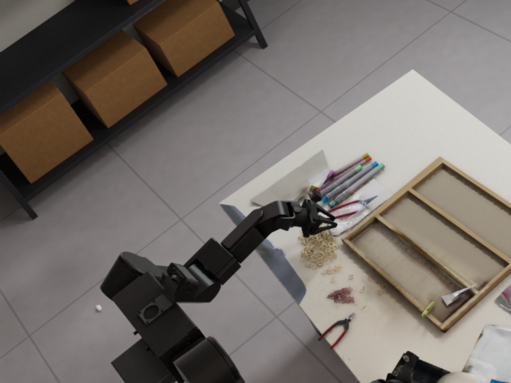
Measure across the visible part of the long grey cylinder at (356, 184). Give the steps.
True size ≈ 22.0 cm
Opposite edges: (328, 206), (383, 164)
Apparent size = √((383 - 328)² + (206 - 164)²) = 69 px
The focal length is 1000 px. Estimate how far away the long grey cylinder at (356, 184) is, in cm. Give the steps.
Depth = focal length · true size / apparent size = 1000 · 22.0 / 69 = 318.8 cm
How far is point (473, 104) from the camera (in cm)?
423.3
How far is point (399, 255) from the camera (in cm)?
286.6
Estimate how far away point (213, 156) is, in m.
4.59
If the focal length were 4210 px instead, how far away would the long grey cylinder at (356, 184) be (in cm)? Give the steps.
Depth = focal length · true size / apparent size = 4210 · 22.0 / 69 = 1342.3 cm
